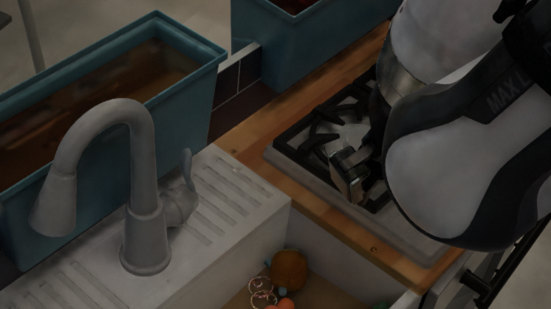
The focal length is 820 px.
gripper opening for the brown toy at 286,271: 1.7 inches
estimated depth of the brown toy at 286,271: 34.2 inches
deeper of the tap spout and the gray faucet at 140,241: the gray faucet
